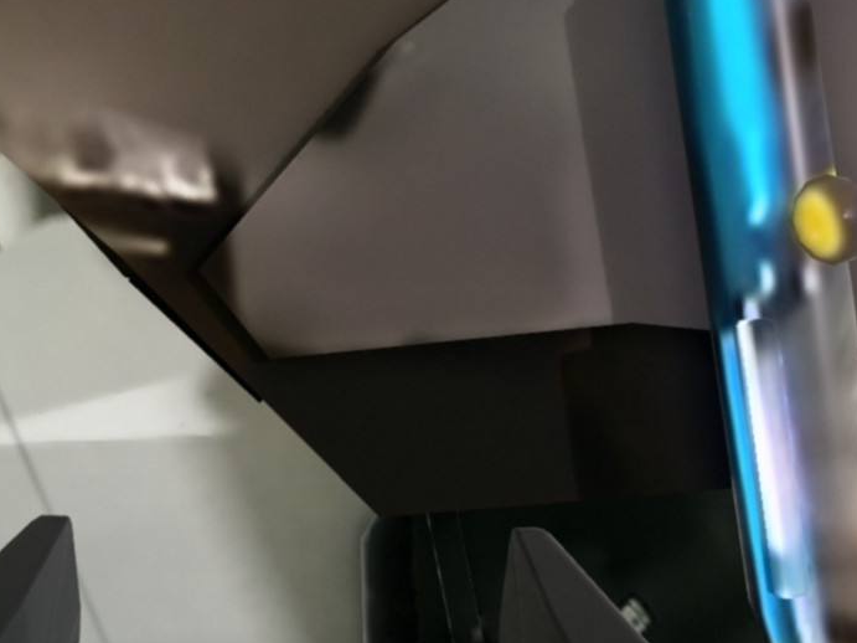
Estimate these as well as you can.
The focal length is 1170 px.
Operator check: the surface at (739, 334) left or right of TCP? Answer in JSON.
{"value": "right"}
Tell me how far the end effector's fingertips are from the surface at (703, 227). Use cm. Answer in JSON.
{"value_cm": 10.3}
In the direction the gripper is pointing, how far off is the surface at (739, 334) in cm? Answer in JSON.
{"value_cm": 6.5}
